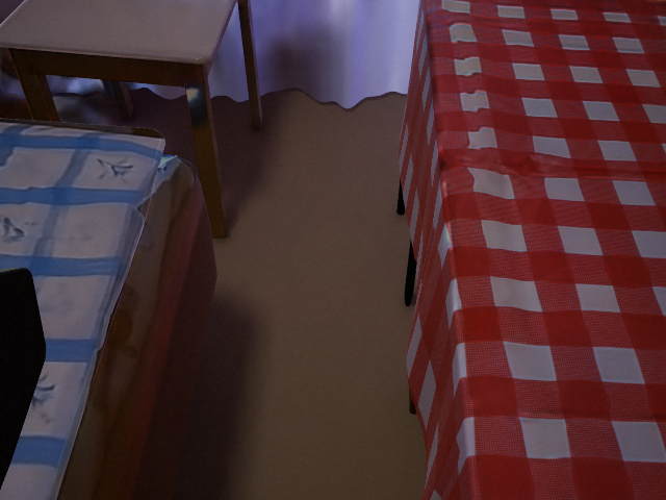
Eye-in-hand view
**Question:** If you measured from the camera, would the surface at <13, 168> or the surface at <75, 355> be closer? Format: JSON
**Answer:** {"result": "surface at <75, 355>"}

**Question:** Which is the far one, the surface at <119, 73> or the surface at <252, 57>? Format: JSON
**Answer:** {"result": "surface at <252, 57>"}

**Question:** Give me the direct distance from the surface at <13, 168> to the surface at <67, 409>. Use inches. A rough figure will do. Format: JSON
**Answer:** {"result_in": 15}

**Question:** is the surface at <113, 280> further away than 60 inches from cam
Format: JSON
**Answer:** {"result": false}

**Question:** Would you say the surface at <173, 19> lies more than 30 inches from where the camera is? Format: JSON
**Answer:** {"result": true}

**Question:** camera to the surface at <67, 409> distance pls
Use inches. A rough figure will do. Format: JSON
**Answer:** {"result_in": 27}

